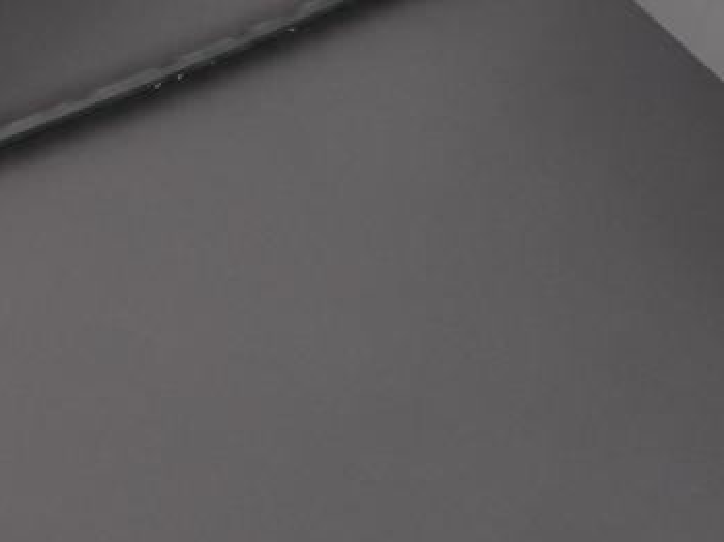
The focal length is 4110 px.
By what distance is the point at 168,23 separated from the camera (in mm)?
1350

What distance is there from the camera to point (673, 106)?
1.35m

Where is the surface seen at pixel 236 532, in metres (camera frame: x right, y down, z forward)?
(-0.039, 0.081, 1.268)

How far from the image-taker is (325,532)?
1270 millimetres

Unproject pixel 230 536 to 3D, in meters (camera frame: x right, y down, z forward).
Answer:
(-0.041, 0.082, 1.268)

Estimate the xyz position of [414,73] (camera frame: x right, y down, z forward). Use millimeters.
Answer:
(17, -65, 1347)

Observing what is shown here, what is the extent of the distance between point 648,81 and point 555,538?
0.17 m

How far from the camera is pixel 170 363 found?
1.29m

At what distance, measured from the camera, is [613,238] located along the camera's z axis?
132.2 cm

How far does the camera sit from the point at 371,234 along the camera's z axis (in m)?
1.32

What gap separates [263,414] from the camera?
128.7 cm

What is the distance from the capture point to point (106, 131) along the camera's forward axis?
1.33 metres

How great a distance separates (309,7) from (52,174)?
103 millimetres

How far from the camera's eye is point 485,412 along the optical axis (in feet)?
4.24

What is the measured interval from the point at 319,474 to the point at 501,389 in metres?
0.07

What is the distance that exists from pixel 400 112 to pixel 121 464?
0.509 ft

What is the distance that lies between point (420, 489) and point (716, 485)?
0.303 feet
